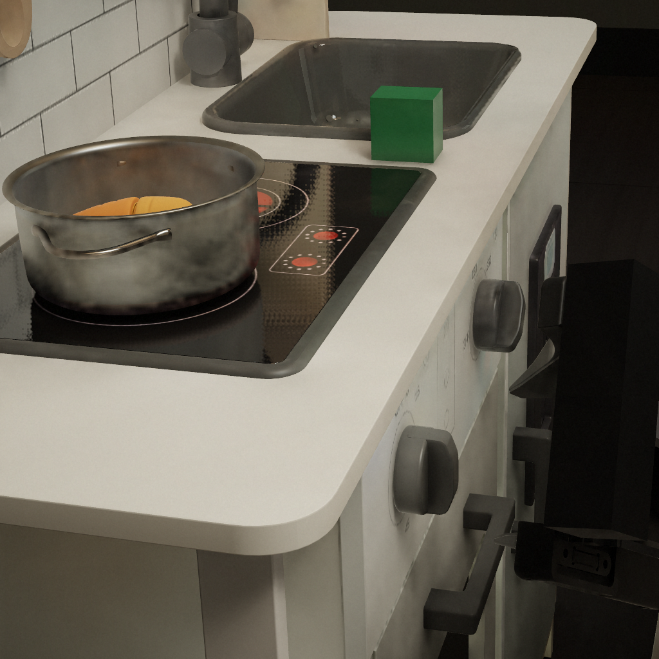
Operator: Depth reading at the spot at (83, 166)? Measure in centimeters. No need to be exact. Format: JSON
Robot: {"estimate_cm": 75}
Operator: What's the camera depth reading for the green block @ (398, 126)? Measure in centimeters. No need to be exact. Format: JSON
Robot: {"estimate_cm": 88}
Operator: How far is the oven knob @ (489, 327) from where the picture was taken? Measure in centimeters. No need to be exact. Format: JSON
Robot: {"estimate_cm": 82}
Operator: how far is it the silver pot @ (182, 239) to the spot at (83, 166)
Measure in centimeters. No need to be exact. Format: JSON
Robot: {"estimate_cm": 11}
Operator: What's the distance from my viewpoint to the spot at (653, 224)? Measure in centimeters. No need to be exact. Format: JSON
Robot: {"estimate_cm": 235}
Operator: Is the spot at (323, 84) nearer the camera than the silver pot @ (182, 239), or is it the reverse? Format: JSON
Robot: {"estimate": "silver pot @ (182, 239)"}
